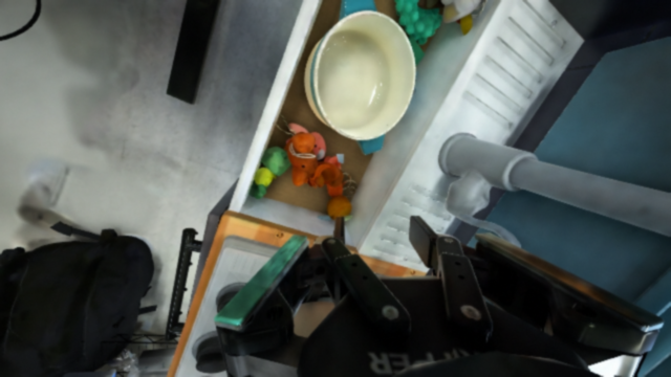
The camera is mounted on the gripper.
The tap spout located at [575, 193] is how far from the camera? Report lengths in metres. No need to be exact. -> 0.13 m.
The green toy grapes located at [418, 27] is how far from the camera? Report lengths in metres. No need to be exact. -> 0.25 m.
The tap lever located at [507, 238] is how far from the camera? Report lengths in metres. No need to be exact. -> 0.16 m.
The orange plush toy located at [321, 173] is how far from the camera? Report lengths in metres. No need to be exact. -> 0.25 m.
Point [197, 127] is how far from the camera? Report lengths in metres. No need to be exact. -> 0.68 m.
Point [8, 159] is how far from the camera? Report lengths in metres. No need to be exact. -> 0.62 m.
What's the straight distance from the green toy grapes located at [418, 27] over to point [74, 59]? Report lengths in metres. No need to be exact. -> 0.88 m.
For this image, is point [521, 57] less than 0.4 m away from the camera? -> Yes.
